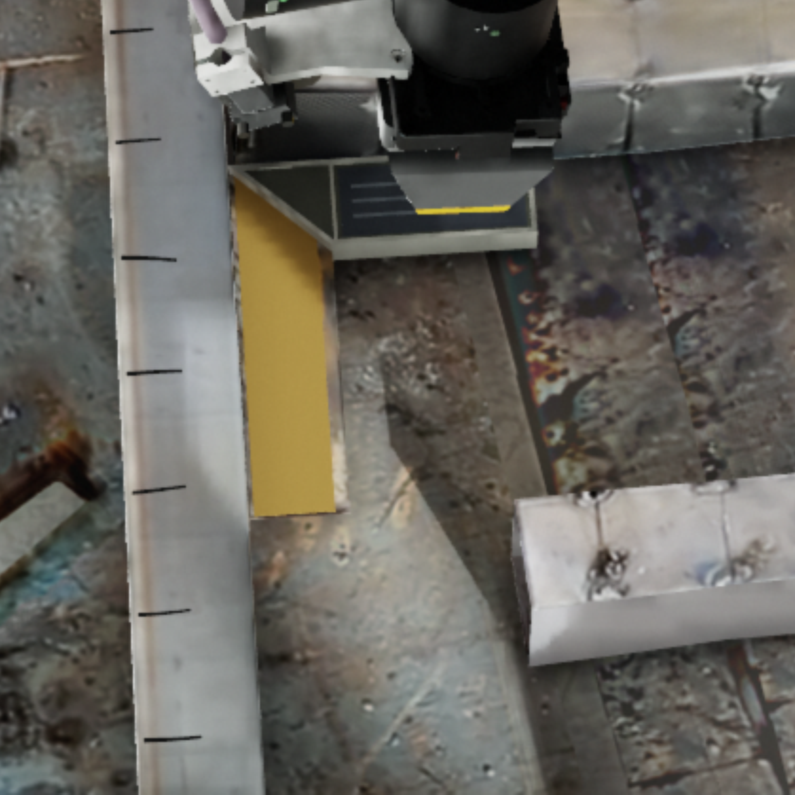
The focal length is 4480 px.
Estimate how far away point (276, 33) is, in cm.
158.8
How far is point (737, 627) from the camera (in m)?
1.767
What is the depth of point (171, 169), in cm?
181.1
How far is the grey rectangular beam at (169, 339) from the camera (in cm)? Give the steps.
Real size ≈ 4.7 cm
Edge pixels: (117, 343), (237, 336)
Size in pixels = √((237 − 117)² + (343 − 336)²) = 120 px
Distance = focal length × real size / size in pixels = 4480 × 4.7 / 120 = 175.5 cm
